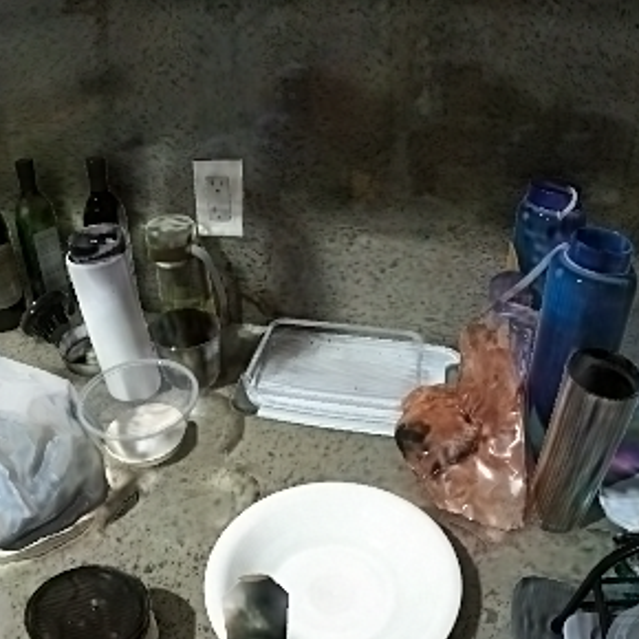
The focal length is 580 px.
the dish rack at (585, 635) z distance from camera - 389 millimetres
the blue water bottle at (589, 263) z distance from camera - 486 millimetres
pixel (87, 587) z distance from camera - 431 millimetres
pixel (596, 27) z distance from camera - 565 millimetres
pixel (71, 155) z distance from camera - 788 millimetres
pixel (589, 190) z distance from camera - 671 millimetres
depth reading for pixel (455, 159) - 689 millimetres
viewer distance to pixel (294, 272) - 819 millimetres
